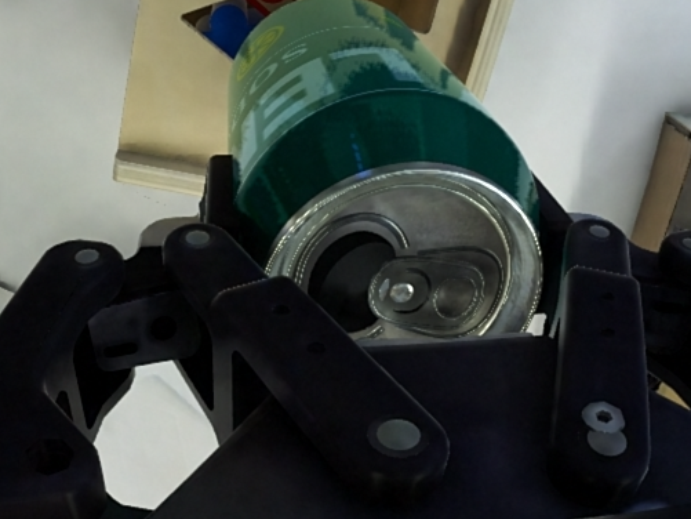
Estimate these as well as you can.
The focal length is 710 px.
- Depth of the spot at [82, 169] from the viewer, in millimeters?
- ~417 mm
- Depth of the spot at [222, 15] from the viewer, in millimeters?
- ~328 mm
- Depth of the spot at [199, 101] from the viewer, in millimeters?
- ~272 mm
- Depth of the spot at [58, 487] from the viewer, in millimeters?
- ~71 mm
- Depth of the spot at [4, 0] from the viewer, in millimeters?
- ~353 mm
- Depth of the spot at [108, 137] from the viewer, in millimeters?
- ~408 mm
